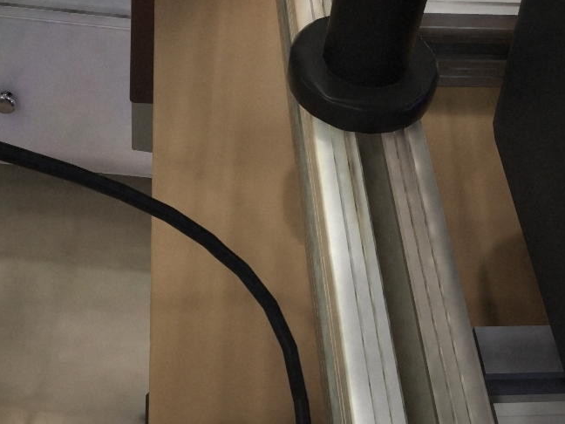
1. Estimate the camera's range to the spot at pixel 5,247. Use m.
1.356 meters.
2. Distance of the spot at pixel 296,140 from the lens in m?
0.327 meters.
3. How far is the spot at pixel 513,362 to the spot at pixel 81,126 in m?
1.056 meters.
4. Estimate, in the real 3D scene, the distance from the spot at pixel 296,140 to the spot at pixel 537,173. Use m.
0.104 meters.
